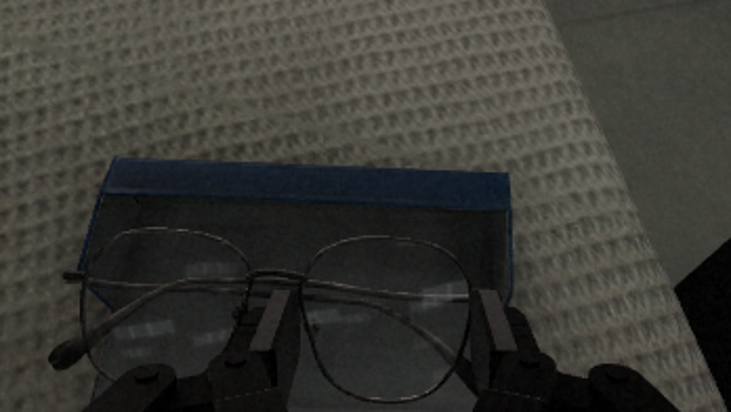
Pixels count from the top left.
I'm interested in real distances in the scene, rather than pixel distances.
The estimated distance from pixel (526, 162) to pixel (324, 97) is 101 millimeters.
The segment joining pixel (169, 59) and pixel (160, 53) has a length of 6 millimeters.
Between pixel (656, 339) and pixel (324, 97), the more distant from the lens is pixel (324, 97).
